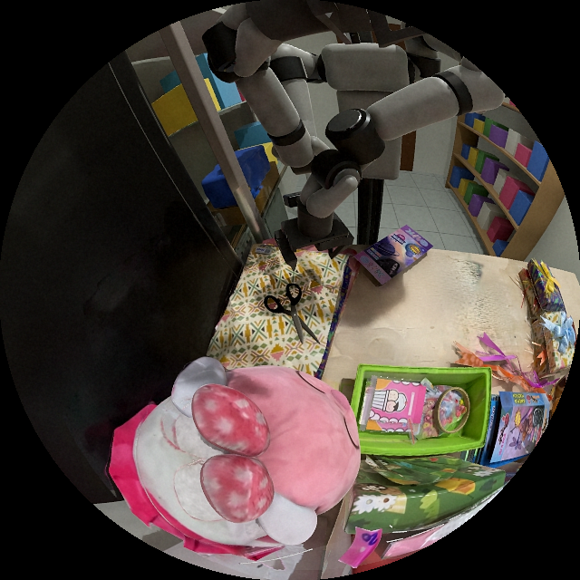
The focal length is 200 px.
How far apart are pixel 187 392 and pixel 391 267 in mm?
444

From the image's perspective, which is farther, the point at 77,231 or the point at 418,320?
the point at 418,320

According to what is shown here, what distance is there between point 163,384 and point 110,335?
0.145 meters

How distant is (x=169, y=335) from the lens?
0.317 metres

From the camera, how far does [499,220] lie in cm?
96.0

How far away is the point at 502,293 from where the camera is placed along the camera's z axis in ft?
1.045

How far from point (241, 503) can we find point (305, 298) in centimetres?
39.5

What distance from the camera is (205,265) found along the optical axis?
0.412m

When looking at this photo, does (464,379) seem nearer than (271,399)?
No

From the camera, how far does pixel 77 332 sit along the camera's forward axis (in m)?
0.147

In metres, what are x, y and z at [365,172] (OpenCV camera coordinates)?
(0.225, -0.348, 0.497)

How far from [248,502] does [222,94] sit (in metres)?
0.814

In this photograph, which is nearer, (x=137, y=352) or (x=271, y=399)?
(x=271, y=399)

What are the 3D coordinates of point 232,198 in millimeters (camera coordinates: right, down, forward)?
(-172, -273, 542)

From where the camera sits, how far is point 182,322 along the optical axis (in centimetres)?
35.1

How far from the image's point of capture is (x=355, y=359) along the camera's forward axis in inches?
14.04

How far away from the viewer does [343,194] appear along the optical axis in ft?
0.756
